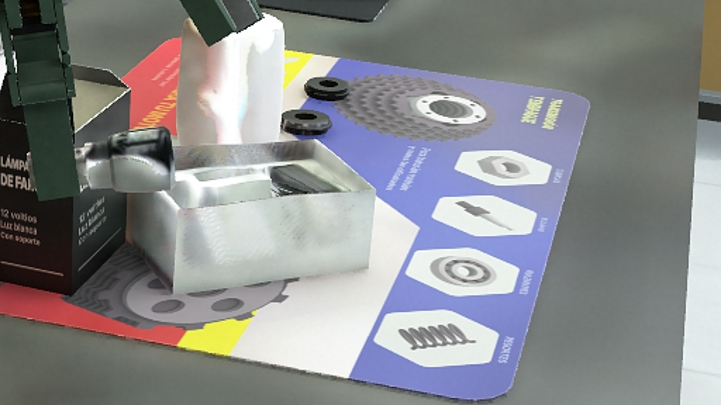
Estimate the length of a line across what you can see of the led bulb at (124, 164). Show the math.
Physical span: about 3.4 cm
Opposite edges: (121, 132), (128, 192)
Apparent span = sqrt((128 - 121)^2 + (192 - 132)^2) = 60 px
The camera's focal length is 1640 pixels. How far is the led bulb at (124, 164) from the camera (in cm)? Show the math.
Depth = focal length * physical span / apparent span = 1640 * 3.4 / 60 = 92.9 cm
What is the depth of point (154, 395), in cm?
91.8
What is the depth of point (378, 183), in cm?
122.8
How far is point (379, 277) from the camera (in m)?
1.076
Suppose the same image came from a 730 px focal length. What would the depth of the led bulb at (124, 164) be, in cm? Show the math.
Depth = focal length * physical span / apparent span = 730 * 3.4 / 60 = 41.4 cm
